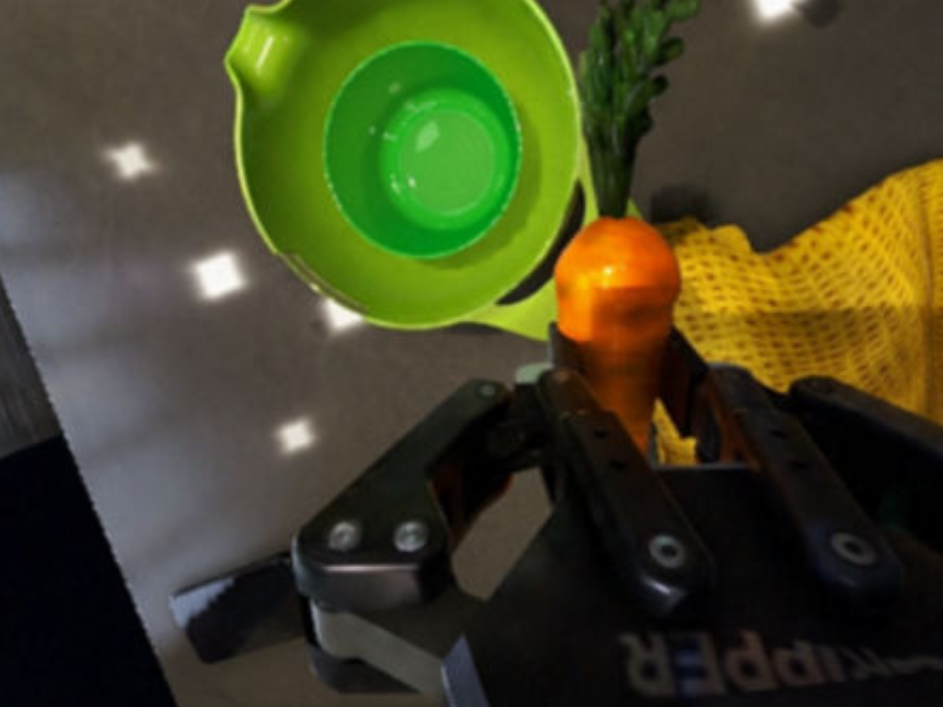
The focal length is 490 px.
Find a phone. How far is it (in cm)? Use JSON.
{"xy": [224, 620], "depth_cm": 43.0}
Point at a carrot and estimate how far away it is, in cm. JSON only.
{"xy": [605, 265], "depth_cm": 13.6}
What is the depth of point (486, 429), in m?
0.107
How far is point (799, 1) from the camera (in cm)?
26.8
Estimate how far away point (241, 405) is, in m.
0.402
